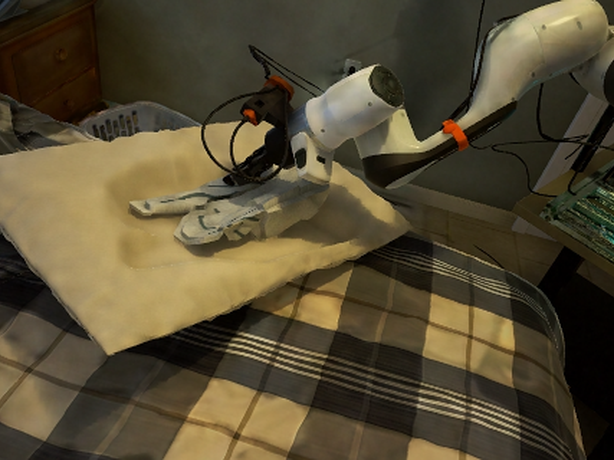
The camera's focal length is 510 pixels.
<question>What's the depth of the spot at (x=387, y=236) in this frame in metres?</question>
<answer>0.98 m.</answer>
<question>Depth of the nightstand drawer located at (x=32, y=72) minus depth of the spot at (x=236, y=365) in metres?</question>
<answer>1.06 m.</answer>
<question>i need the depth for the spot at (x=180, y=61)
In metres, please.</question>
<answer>2.25 m.</answer>
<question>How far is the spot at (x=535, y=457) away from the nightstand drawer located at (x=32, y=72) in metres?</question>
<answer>1.94 m.</answer>
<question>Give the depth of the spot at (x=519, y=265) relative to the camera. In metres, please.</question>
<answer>2.18 m.</answer>
